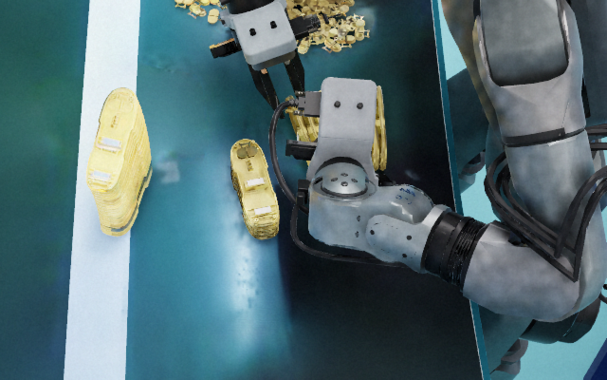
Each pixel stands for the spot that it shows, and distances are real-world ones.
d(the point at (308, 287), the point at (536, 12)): 37 centimeters
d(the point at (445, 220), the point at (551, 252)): 10 centimeters
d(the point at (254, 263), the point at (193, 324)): 9 centimeters
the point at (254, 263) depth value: 141 centimeters
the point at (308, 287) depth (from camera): 140 centimeters
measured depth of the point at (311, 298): 139 centimeters
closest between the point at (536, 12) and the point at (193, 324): the point at (536, 12)
